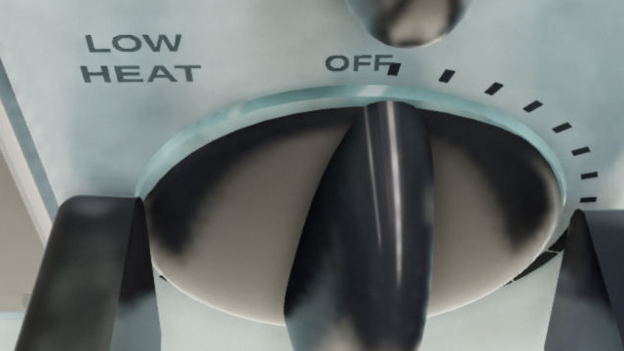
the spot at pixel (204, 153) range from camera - 3.4in
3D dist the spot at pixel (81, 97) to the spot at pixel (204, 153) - 0.4in
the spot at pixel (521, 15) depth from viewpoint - 2.9in
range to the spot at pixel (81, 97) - 3.2in
